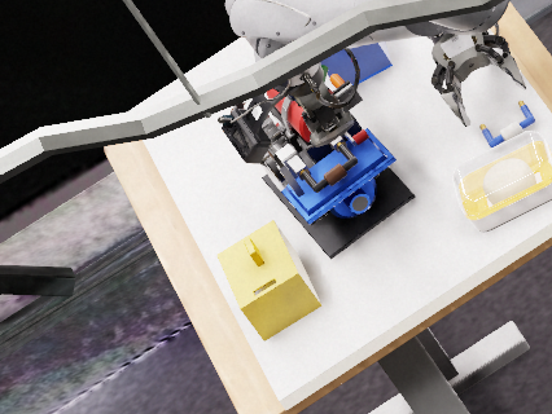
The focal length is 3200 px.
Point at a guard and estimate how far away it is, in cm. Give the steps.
Pixel: (261, 250)
Edges: (242, 238), (294, 323)
Size in the image = √((294 - 242)² + (323 - 238)²) = 100 px
True size ≈ 13.2 cm
Depth = focal length · true size / size in the image = 3200 · 13.2 / 100 = 422.4 cm
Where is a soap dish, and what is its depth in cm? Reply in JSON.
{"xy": [491, 215], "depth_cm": 410.0}
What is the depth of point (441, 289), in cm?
408.2
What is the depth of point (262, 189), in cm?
439.7
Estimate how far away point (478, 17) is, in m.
3.699
